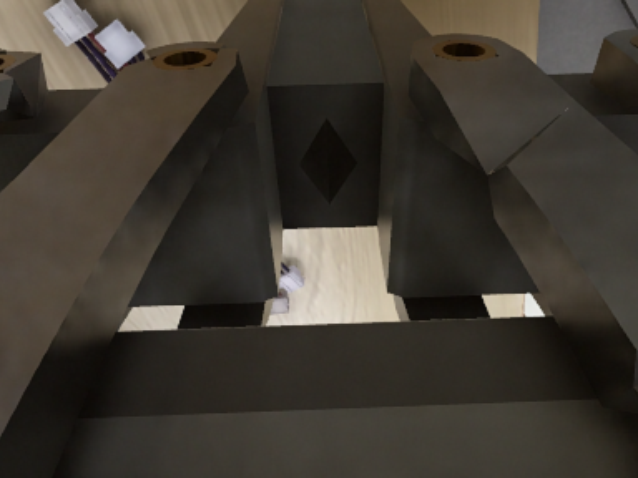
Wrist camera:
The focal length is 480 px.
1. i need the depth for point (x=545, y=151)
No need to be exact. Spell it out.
Three centimetres
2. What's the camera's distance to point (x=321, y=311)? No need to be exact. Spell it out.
Twenty-one centimetres
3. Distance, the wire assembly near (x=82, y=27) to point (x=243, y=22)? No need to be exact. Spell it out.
Eight centimetres
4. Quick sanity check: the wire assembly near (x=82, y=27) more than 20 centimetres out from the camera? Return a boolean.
False
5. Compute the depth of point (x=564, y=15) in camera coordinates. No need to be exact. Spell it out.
Forty-three centimetres
